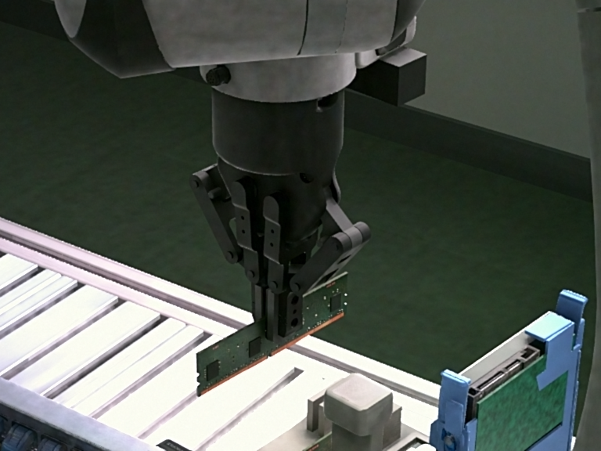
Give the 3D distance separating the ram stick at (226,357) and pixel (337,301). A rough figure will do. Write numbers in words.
four inches

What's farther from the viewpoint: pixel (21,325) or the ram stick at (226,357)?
pixel (21,325)

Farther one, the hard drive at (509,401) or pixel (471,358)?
pixel (471,358)

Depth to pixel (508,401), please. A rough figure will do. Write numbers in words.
thirty-seven inches

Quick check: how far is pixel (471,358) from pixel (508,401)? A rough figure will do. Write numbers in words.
seventy-one inches

